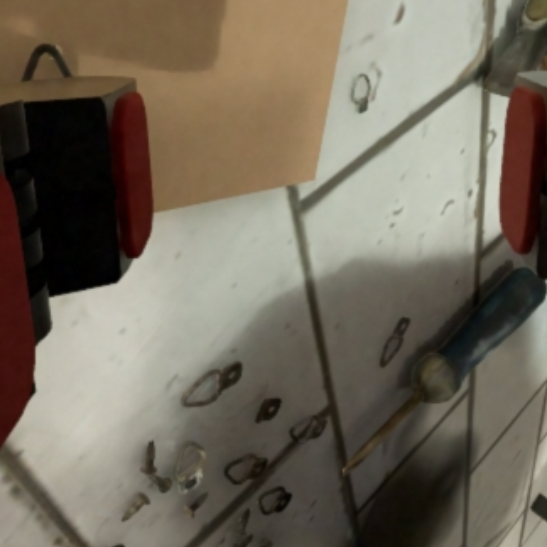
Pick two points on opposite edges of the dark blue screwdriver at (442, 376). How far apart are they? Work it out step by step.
Physical span ≈ 2.7 cm
Opposite edges: (423, 357), (457, 391)
Apparent span = sqrt((457 - 423)^2 + (391 - 357)^2) = 48 px
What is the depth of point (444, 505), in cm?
57.2
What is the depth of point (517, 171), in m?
0.145
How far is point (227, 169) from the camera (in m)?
0.225
